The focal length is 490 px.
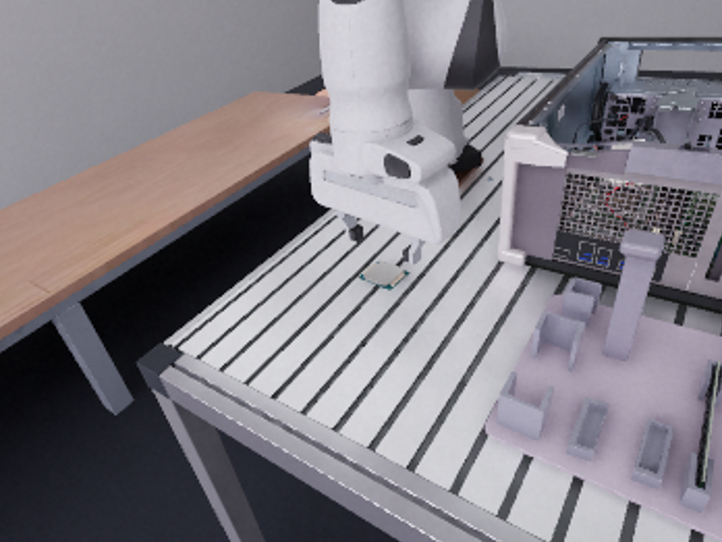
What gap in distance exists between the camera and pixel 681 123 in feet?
2.646

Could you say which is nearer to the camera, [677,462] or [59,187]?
[677,462]

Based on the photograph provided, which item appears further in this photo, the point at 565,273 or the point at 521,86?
the point at 521,86

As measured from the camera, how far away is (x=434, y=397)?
495 millimetres

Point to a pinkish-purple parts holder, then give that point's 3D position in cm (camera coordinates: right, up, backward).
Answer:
(621,439), at (21.9, -14.3, -43.7)

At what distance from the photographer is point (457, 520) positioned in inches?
15.65

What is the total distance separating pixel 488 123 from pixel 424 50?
2.001ft

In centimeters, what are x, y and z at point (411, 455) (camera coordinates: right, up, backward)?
(4.3, -16.4, -44.5)

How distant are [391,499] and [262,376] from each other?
0.647ft

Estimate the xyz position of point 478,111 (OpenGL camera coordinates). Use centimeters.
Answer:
(25.9, 36.3, -113.8)

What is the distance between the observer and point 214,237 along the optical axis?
2385 millimetres

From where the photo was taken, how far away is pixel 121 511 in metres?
1.263

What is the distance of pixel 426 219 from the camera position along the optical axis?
52.1cm

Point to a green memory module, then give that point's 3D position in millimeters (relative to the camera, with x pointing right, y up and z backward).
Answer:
(700,480), at (246, -153, -379)

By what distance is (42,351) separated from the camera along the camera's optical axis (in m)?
1.814

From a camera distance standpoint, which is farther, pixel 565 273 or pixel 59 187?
pixel 59 187

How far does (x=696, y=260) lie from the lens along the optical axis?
53.6 cm

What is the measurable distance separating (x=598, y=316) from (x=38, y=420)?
169.6cm

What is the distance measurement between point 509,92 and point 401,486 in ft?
3.460
